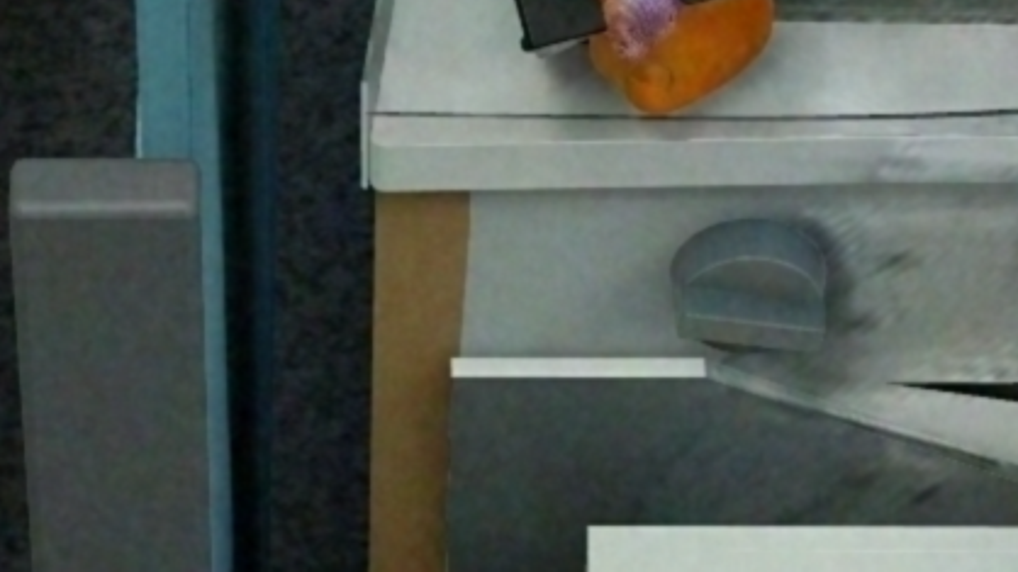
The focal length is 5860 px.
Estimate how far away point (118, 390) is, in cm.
138.3
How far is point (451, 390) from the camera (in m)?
1.605
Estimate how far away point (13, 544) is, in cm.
226.1
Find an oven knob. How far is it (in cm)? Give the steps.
Location: (748, 266)
Edge pixels: (672, 286), (824, 286)
Apparent size = 824 − 672 = 152 px
Actual size ≈ 4.1 cm
Distance = focal length × actual size / apparent size = 5860 × 4.1 / 152 = 158.1 cm
